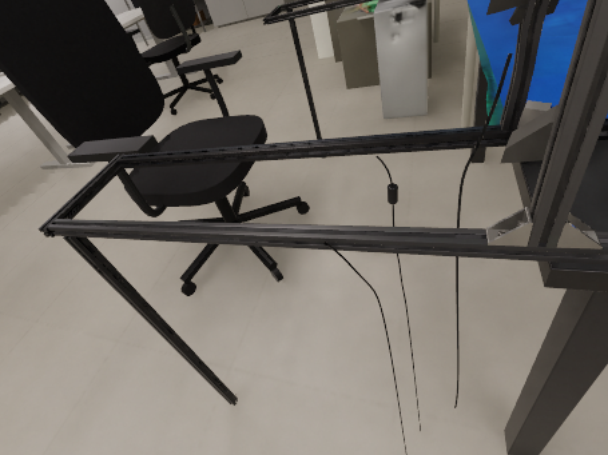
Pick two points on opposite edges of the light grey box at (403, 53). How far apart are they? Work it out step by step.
True size ≈ 23.6 cm
Opposite edges: (376, 53), (427, 53)
Size in pixels = 427 − 376 = 51 px
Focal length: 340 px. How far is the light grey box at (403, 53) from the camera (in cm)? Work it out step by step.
Distance from the camera = focal length × true size ÷ size in pixels = 340 × 23.6 ÷ 51 = 157.3 cm
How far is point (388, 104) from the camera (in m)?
1.867
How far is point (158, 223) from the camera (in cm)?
46.3
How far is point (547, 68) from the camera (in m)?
0.517
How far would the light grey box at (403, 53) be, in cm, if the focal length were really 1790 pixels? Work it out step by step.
Distance from the camera = focal length × true size ÷ size in pixels = 1790 × 23.6 ÷ 51 = 828.3 cm
